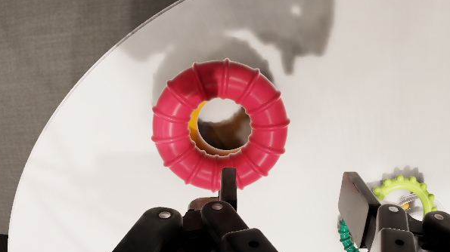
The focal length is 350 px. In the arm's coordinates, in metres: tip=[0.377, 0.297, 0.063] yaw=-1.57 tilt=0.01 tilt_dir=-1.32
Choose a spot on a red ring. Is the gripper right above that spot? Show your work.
Red ring: pixel (268, 124)
Where the gripper would land: (273, 139)
Error right in the picture ≈ -0.004 m
Error up in the picture ≈ 0.011 m
Picture right, in the arm's axes = (cos(yaw), sin(yaw)) = (cos(-1.57), sin(-1.57)) = (0.001, -1.000)
Picture up, in the arm's axes = (-sin(yaw), cos(yaw)) = (1.000, 0.001)
Move = error right × picture right + error up × picture up = -0.004 × (0.001, -1.000) + 0.011 × (1.000, 0.001) = (0.011, 0.004) m
Goal = tip + move = (0.377, 0.297) + (0.011, 0.004) = (0.388, 0.301) m
Distance to move = √(0.011² + 0.004²) = 0.012 m
Lined up (within 0.02 m)? 0.012 < 0.02, so yes
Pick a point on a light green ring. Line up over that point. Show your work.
Light green ring: pixel (410, 184)
Where the gripper would land: (273, 139)
Error right in the picture ≈ 0.132 m
Error up in the picture ≈ -0.048 m
Picture right, in the arm's axes = (cos(yaw), sin(yaw)) = (cos(-1.57), sin(-1.57)) = (0.001, -1.000)
Picture up, in the arm's axes = (-sin(yaw), cos(yaw)) = (1.000, 0.001)
Move = error right × picture right + error up × picture up = 0.132 × (0.001, -1.000) + (-0.048) × (1.000, 0.001) = (-0.048, -0.132) m
Goal = tip + move = (0.377, 0.297) + (-0.048, -0.132) = (0.329, 0.165) m
Distance to move = √((-0.048)² + (-0.132)²) = 0.140 m
Lined up already (within 0.02 m)? 0.140 ≥ 0.02, so no
